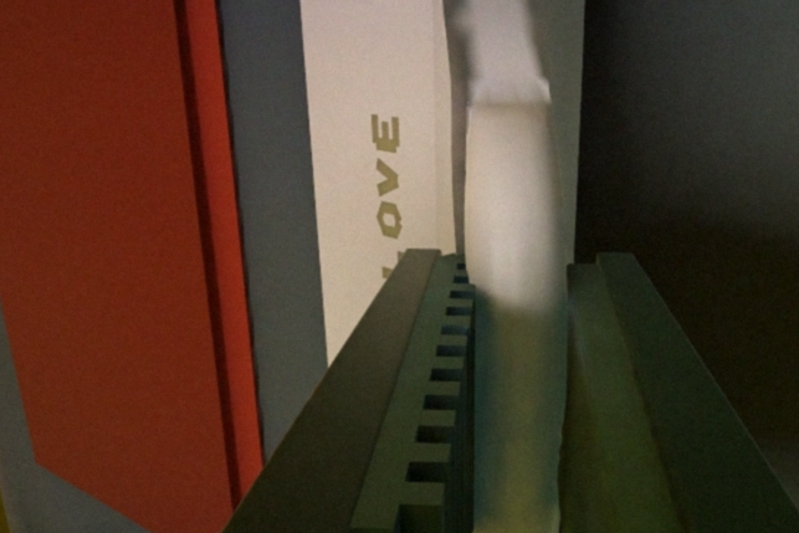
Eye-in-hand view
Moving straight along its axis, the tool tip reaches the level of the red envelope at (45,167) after 13.9 cm.
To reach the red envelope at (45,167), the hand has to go left.
